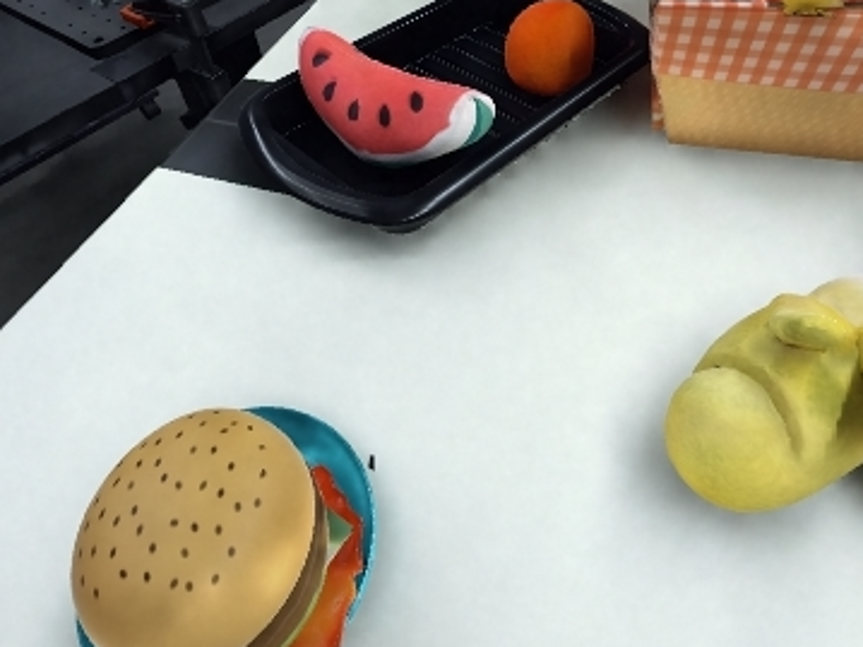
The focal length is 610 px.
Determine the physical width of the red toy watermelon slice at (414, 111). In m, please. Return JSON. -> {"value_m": 0.051}
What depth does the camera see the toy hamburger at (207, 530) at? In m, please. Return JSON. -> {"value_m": 0.154}
